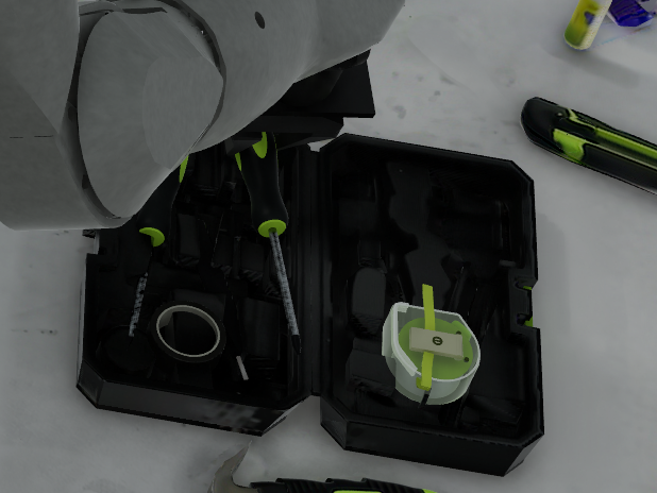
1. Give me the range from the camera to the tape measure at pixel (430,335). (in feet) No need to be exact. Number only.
9
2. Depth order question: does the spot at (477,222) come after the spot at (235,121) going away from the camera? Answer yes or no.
yes
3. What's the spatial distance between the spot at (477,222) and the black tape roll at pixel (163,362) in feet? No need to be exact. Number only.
1
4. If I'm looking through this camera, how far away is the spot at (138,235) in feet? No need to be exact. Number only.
9
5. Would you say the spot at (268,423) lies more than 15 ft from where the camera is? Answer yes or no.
no
